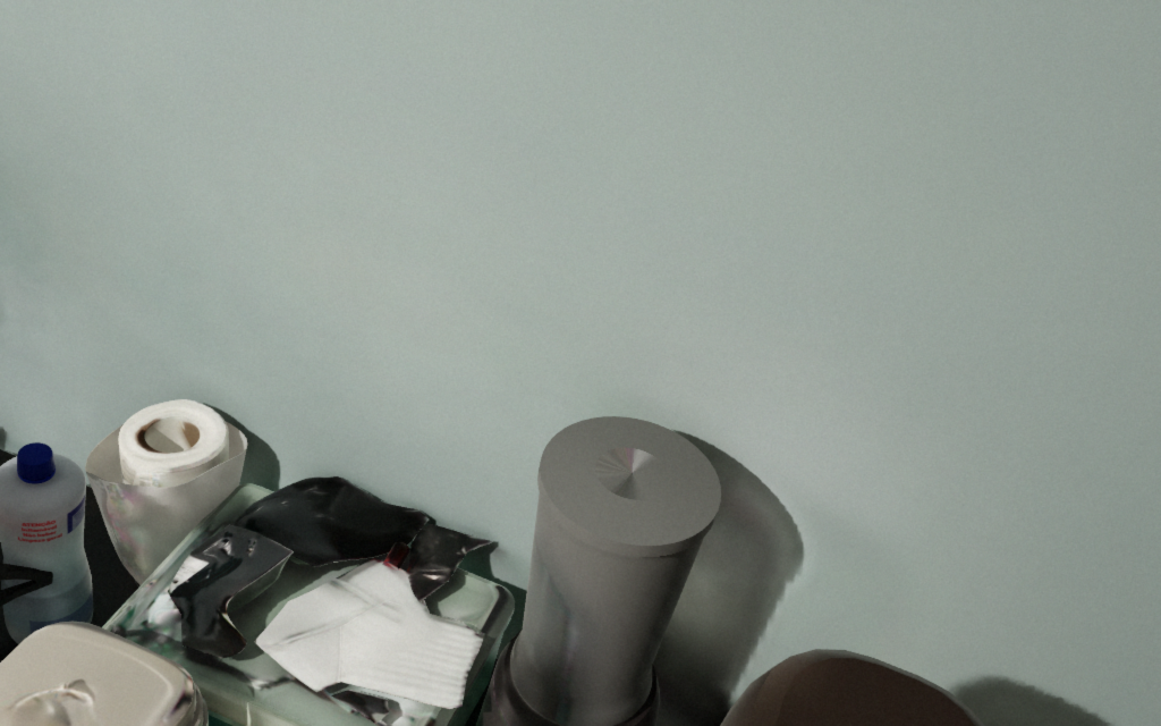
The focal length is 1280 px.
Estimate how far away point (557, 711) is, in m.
1.127
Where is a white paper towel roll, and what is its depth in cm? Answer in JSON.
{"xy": [183, 466], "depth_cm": 126.0}
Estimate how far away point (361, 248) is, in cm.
116.1
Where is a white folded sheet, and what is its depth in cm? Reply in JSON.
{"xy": [397, 638], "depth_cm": 119.9}
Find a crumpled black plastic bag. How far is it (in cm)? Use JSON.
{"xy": [244, 554], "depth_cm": 121.9}
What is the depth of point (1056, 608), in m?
1.106
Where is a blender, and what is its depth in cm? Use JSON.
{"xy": [655, 520], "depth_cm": 99.7}
